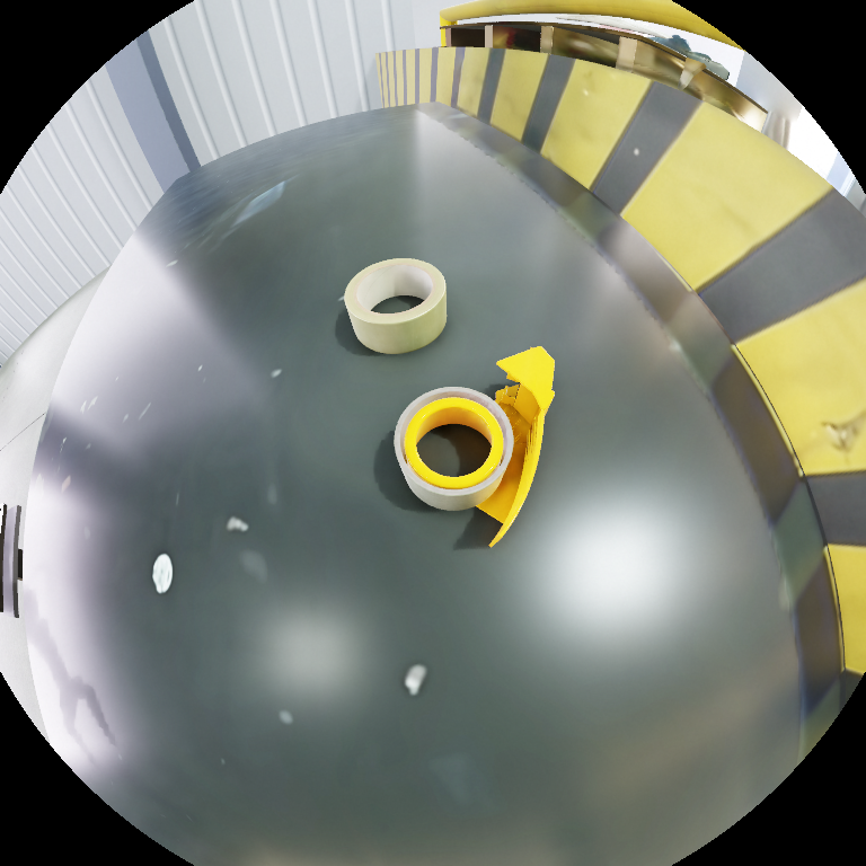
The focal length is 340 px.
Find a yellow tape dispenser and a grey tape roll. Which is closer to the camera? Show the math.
Yellow tape dispenser: at (527, 365), depth ≈ 25.2 cm
Grey tape roll: at (434, 494), depth ≈ 22.5 cm
Comparison: 22.5 < 25.2
Answer: grey tape roll
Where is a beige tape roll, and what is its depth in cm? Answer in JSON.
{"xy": [416, 282], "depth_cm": 34.8}
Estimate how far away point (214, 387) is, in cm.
33.5
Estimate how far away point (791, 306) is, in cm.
21.9
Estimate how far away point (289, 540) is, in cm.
26.0
